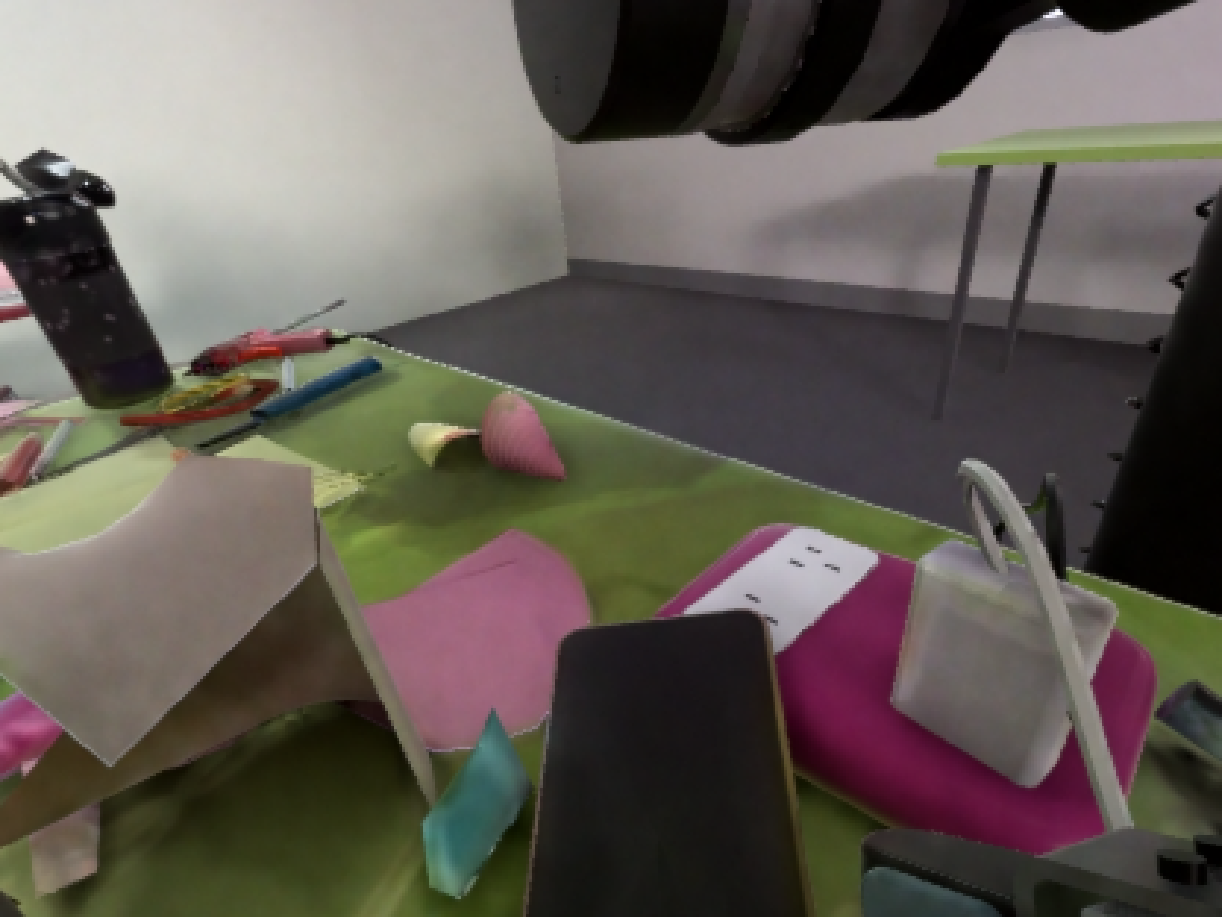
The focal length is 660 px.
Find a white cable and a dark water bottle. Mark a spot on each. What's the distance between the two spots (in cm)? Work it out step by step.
White cable: pixel (1067, 653), depth ≈ 11.6 cm
Dark water bottle: pixel (54, 251), depth ≈ 54.2 cm
Gap in the image plane ≈ 59.7 cm
Depth gap = 54.2 - 11.6 = 42.6 cm
Total distance = √(gap in the image plane² + depth gap²) = √(59.7² + 42.6²) = 73.3 cm
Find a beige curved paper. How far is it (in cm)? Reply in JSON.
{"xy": [151, 642], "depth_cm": 13.4}
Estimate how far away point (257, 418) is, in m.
0.539
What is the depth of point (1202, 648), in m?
0.244
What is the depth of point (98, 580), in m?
0.144
